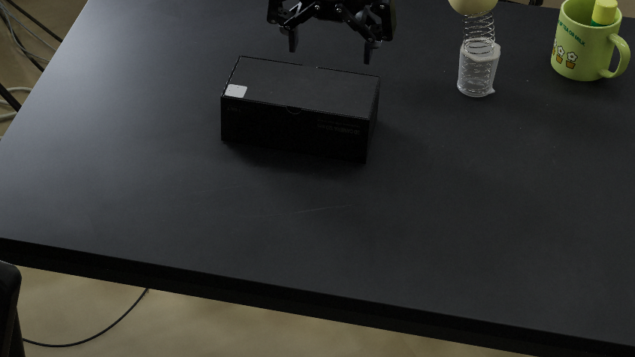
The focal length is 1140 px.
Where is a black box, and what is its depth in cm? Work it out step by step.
Location: (306, 92)
Edge pixels: (230, 79), (373, 100)
Apparent span = √((373 - 230)² + (100 - 79)²) = 145 px
Physical span ≈ 19.4 cm
Depth = focal length × physical span / apparent span = 1140 × 19.4 / 145 = 152.5 cm
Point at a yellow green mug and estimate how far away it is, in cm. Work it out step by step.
Location: (582, 46)
Edge pixels: (556, 33), (628, 46)
Apparent span = √((628 - 556)² + (46 - 33)²) = 73 px
Physical span ≈ 10.6 cm
Depth = focal length × physical span / apparent span = 1140 × 10.6 / 73 = 165.5 cm
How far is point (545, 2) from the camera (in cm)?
319.0
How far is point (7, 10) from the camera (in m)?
3.12
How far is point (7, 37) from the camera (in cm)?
304.4
